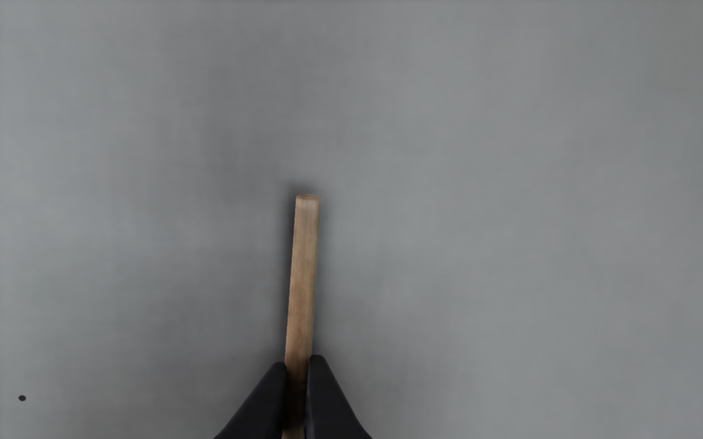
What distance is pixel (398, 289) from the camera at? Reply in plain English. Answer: Pixel (398, 289) lies at roughly 0.113 metres from the camera.
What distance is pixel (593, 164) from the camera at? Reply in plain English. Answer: Pixel (593, 164) lies at roughly 0.109 metres from the camera.
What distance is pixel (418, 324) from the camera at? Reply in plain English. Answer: Pixel (418, 324) lies at roughly 0.117 metres from the camera.
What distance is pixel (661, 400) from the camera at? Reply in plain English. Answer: Pixel (661, 400) lies at roughly 0.135 metres from the camera.
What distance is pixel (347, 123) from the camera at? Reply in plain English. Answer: Pixel (347, 123) lies at roughly 0.100 metres from the camera.
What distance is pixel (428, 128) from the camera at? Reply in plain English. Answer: Pixel (428, 128) lies at roughly 0.102 metres from the camera.
